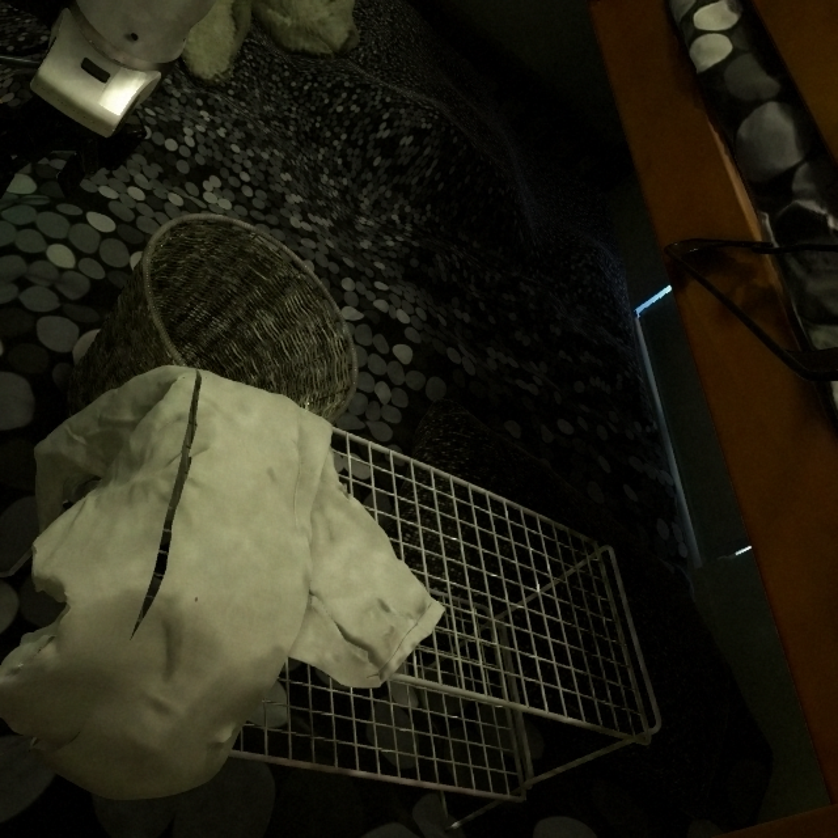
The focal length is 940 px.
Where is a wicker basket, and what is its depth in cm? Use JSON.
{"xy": [106, 362], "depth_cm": 103.8}
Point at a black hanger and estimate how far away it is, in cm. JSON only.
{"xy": [801, 363], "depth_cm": 53.2}
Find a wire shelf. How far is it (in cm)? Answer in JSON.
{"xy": [604, 580], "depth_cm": 109.0}
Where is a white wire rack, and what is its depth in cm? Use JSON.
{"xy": [337, 769], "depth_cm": 92.1}
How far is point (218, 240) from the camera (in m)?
1.11
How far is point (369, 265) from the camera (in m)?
1.74
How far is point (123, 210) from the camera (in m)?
1.35
